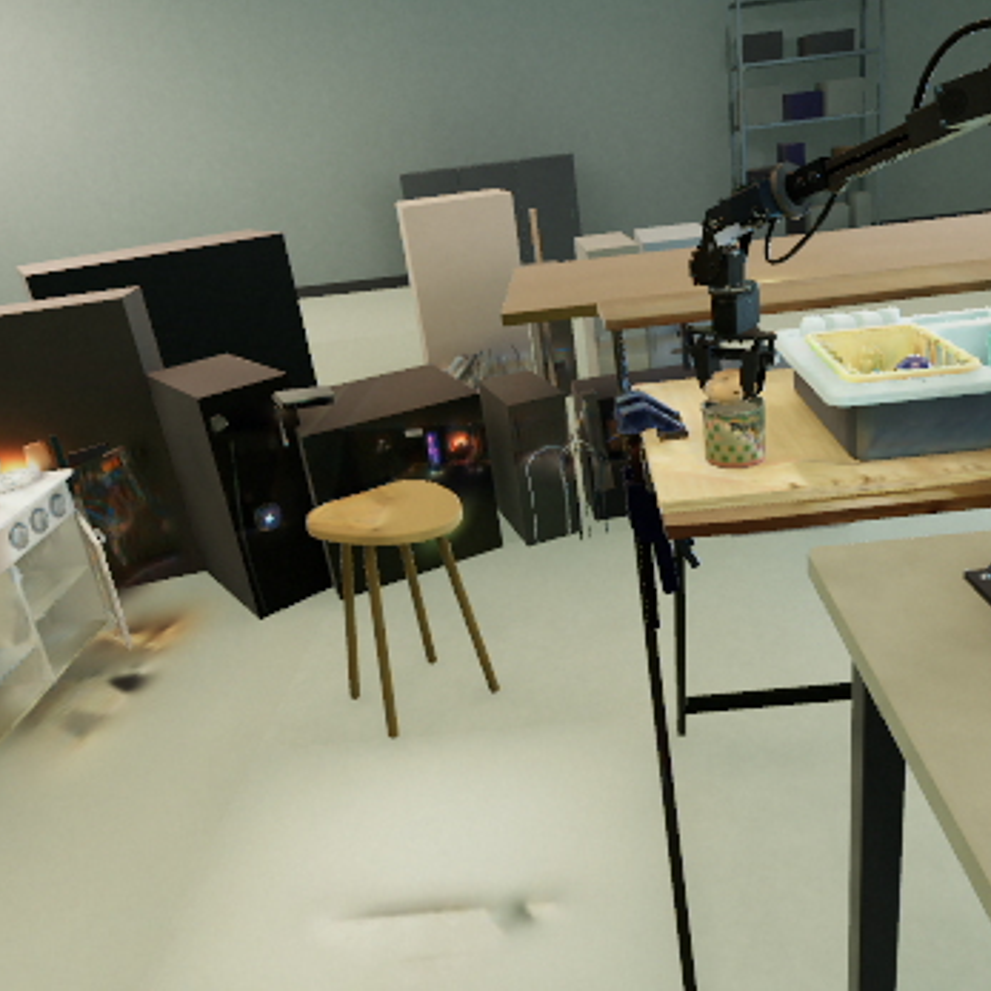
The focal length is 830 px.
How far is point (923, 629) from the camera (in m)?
0.593
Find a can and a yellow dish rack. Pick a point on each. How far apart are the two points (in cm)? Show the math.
Can: at (723, 452), depth ~ 83.7 cm
Yellow dish rack: at (875, 349), depth ~ 91.0 cm
Offset across the image ~ 21.2 cm
Depth offset = 91.0 - 83.7 = 7.3 cm
Straight-line distance = sqrt(offset across the image**2 + depth offset**2) = sqrt(21.2**2 + 7.3**2) = 22.4 cm
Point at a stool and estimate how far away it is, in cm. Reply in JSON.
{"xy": [406, 512], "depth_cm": 156.8}
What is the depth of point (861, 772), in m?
0.693
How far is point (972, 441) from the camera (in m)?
0.804
